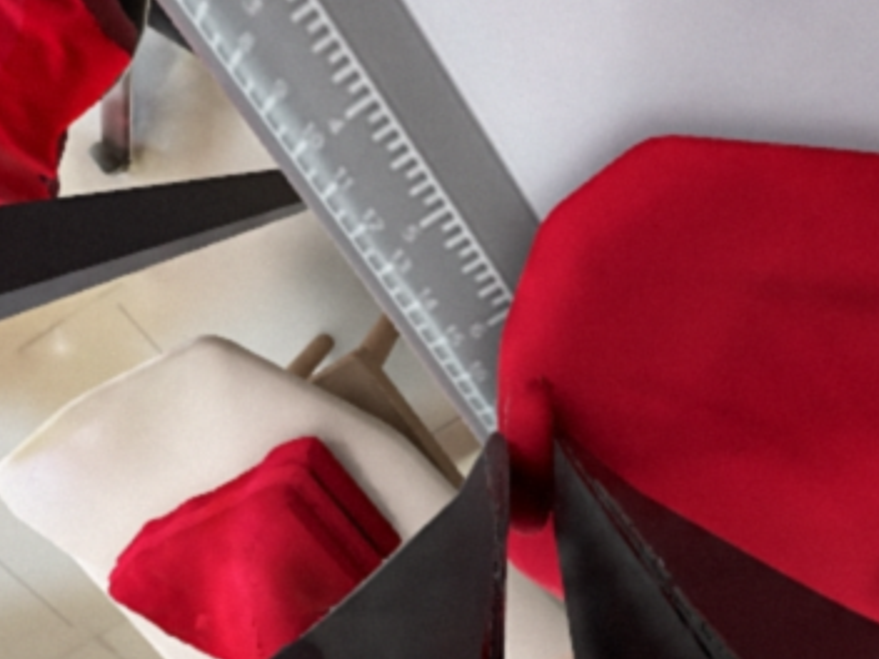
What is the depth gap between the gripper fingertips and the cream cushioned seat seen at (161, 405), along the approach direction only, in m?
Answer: 0.208 m
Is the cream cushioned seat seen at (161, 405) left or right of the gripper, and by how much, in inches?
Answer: 11.5 in to the left
